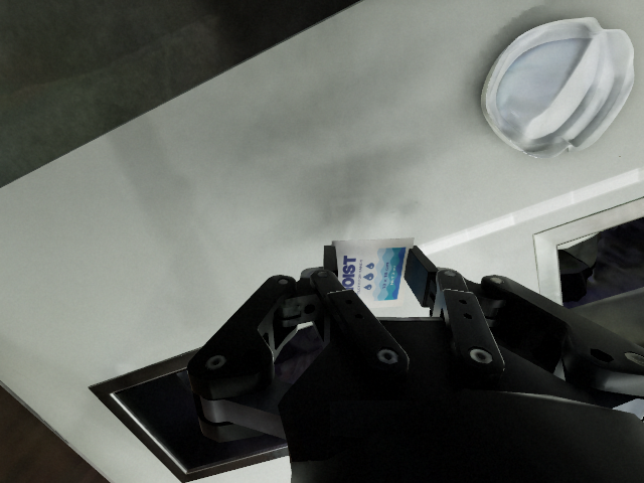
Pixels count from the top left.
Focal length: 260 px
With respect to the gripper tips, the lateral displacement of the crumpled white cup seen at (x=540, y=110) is 11.3 cm to the right.
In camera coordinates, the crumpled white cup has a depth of 17.2 cm.
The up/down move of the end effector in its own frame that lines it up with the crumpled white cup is 9.1 cm up.
